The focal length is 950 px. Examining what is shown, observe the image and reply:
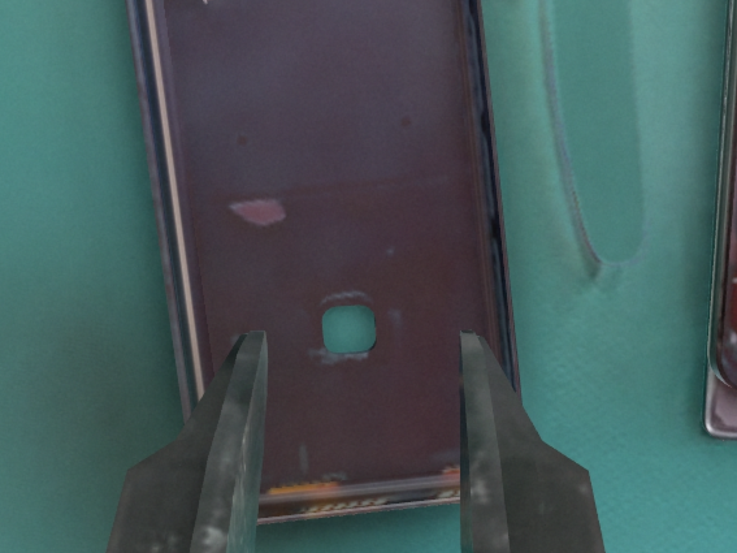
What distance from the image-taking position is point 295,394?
0.225 m

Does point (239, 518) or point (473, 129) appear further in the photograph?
point (473, 129)

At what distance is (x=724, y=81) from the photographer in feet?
0.700

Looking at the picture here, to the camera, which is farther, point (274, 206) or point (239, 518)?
point (274, 206)

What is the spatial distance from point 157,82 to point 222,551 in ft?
0.443

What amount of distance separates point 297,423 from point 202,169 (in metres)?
0.063

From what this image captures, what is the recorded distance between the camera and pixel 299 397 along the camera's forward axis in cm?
22.5

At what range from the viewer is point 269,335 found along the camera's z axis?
223mm

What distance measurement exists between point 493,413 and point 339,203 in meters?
0.101

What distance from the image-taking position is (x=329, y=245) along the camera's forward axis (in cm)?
22.1

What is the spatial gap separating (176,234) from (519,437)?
0.119 meters

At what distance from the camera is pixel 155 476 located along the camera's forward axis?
11.5 cm

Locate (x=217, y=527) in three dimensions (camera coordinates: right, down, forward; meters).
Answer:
(-0.017, 0.028, 0.109)

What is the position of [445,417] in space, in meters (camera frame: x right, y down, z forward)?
(0.018, 0.033, 0.225)

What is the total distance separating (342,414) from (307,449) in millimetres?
12

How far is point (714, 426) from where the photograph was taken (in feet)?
0.731

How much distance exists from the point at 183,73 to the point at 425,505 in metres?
0.113

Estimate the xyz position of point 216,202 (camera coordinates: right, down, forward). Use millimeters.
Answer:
(-35, -17, 220)

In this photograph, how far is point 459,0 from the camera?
8.39 inches

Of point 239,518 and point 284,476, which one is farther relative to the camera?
point 284,476

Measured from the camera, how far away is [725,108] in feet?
0.691
